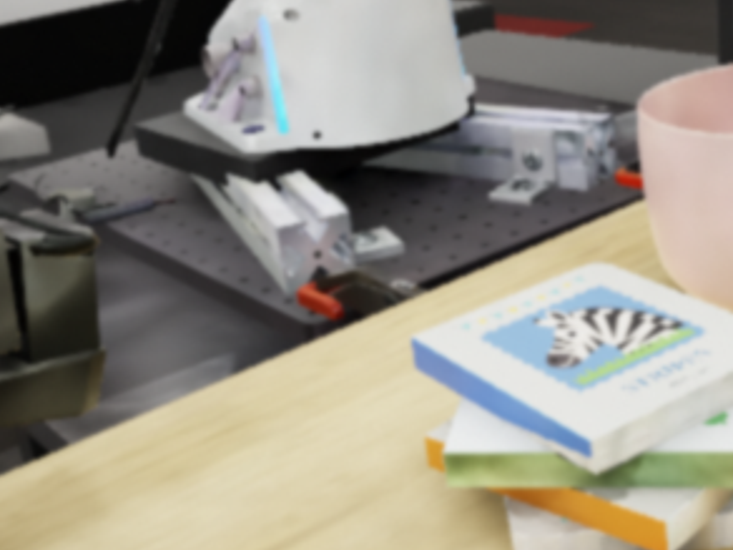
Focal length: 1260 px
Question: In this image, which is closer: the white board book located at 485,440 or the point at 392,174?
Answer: The white board book located at 485,440, it seems.

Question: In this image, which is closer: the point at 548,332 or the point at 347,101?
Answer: The point at 548,332, it seems.

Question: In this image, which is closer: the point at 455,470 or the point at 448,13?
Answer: The point at 455,470, it seems.

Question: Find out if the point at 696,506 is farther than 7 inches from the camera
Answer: yep

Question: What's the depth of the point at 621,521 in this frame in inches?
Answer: It's about 15.1 inches away.

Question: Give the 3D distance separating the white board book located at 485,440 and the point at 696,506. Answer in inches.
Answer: Straight line: 2.7 inches.

